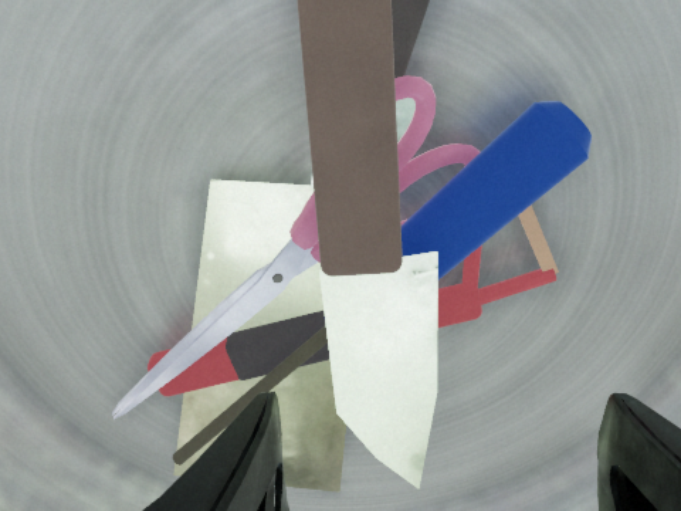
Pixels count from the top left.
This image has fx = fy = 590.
**depth of the blue handled screwdriver at column 471, row 216
Use cm. Format: JSON**
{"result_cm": 20.8}

**Estimate depth: the kitchen knife at column 362, row 172. Use cm. Format: JSON**
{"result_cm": 18.7}

**Compute the depth of the pink scissors at column 304, row 257 in camera coordinates. Use cm. Format: JSON**
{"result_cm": 23.2}

**distance camera the spot at pixel column 236, row 203
Use cm. Format: JSON**
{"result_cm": 23.2}

**Tell me: the spot at pixel column 531, row 361 or the spot at pixel column 477, row 243, which is nearer the camera? Format: JSON**
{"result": "spot at pixel column 477, row 243"}

**Hey, which is nearer the camera, the spot at pixel column 122, row 260 or the spot at pixel column 433, row 257? Format: JSON**
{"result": "spot at pixel column 433, row 257"}

